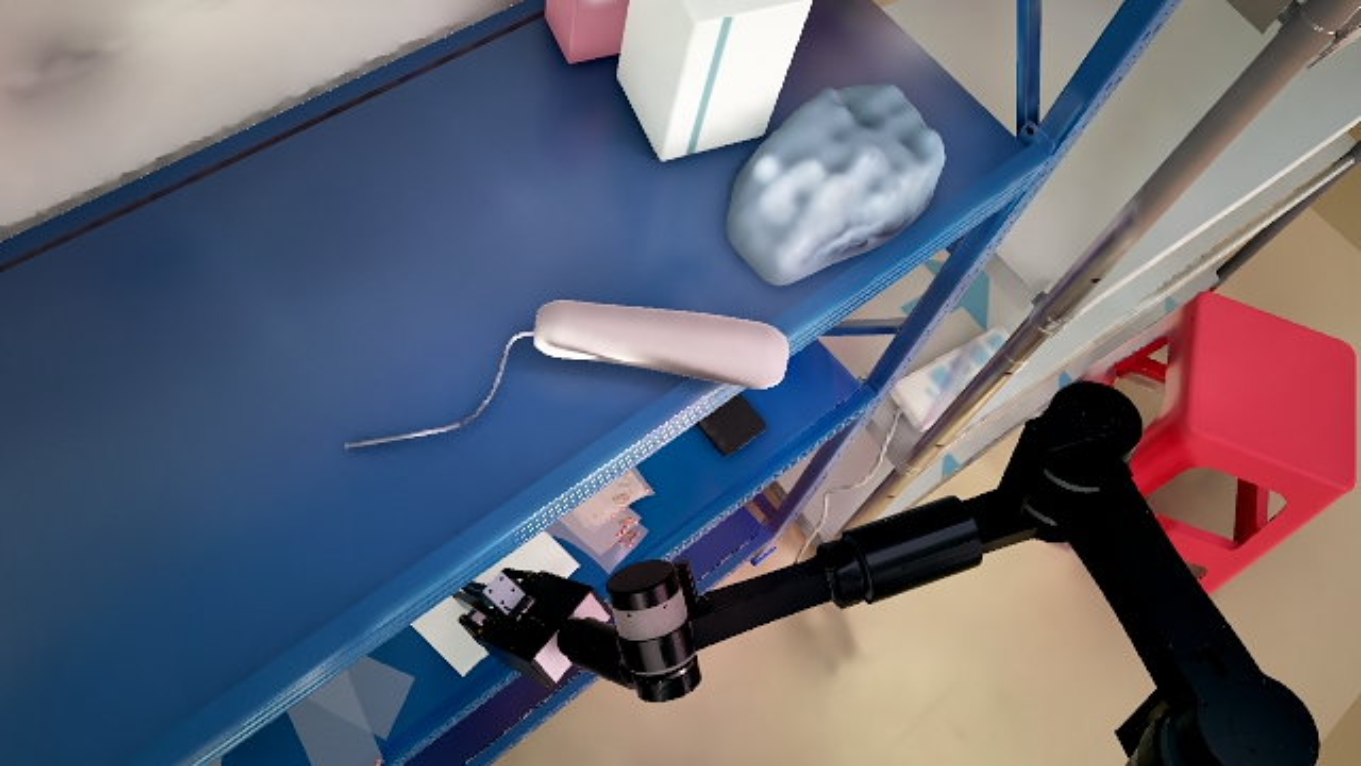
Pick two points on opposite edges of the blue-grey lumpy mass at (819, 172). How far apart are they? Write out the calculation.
Physical size ≈ 13.2 cm
Opposite edges: (779, 127), (883, 244)
Apparent size = √((883 − 779)² + (244 − 127)²) = 157 px
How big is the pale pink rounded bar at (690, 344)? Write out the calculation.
Physical size ≈ 18.6 cm
Opposite edges: (536, 319), (786, 360)
Apparent size = √((786 − 536)² + (360 − 319)²) = 253 px
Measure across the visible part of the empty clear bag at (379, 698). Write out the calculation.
Physical size ≈ 5.5 cm
Opposite edges: (353, 686), (399, 708)
Apparent size = √((399 − 353)² + (708 − 686)²) = 51 px
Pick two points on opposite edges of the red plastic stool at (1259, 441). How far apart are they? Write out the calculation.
Physical size ≈ 42.7 cm
Opposite edges: (1172, 311), (1311, 518)
Apparent size = √((1311 − 1172)² + (518 − 311)²) = 249 px
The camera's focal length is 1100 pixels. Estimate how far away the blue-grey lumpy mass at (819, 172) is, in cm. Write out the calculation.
Distance from the camera = focal length × physical size / apparent size = 1100 × 13.2 / 157 = 92.5 cm
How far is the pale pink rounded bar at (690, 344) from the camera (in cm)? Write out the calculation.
Distance from the camera = focal length × physical size / apparent size = 1100 × 18.6 / 253 = 80.9 cm
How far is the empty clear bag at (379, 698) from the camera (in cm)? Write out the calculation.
Distance from the camera = focal length × physical size / apparent size = 1100 × 5.5 / 51 = 118.6 cm
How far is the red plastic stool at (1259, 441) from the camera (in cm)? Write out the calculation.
Distance from the camera = focal length × physical size / apparent size = 1100 × 42.7 / 249 = 188.6 cm
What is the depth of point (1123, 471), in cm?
86.3
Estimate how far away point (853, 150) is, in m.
0.912
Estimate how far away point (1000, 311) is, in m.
1.792
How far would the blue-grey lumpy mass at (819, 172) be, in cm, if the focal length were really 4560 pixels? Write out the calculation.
Distance from the camera = focal length × physical size / apparent size = 4560 × 13.2 / 157 = 383.4 cm
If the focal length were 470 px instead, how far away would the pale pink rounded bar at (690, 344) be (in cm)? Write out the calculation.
Distance from the camera = focal length × physical size / apparent size = 470 × 18.6 / 253 = 34.6 cm
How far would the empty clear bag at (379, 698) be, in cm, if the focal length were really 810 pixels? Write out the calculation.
Distance from the camera = focal length × physical size / apparent size = 810 × 5.5 / 51 = 87.4 cm
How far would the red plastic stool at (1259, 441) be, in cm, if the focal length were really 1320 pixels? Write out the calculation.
Distance from the camera = focal length × physical size / apparent size = 1320 × 42.7 / 249 = 226.4 cm
